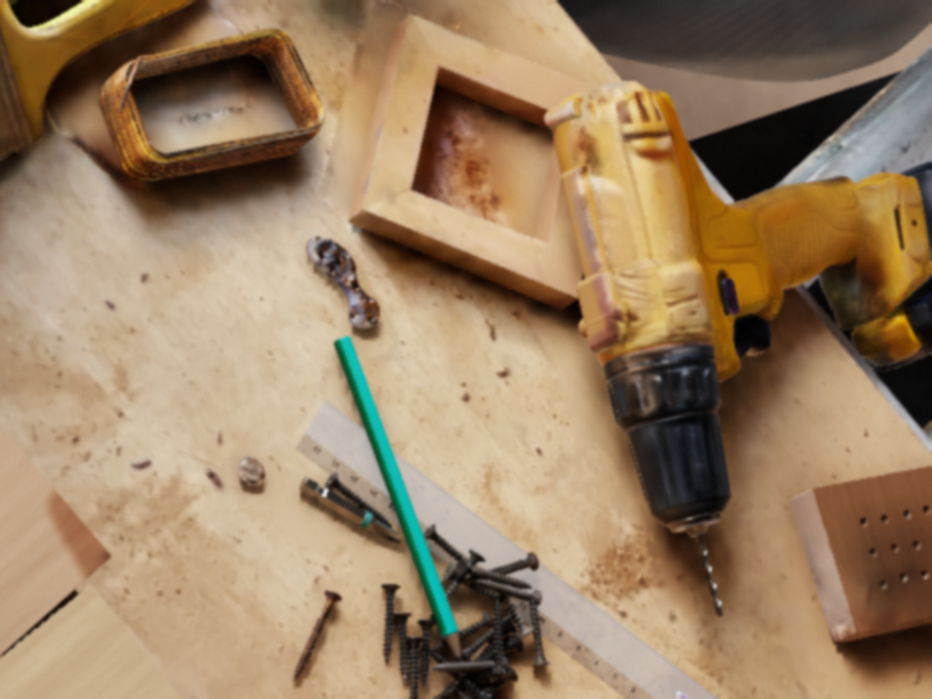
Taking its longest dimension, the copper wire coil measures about 0.09 m.
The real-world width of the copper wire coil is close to 0.05 m.
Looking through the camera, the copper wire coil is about 1.88 m away.
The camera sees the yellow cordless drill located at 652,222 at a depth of 1.88 m.
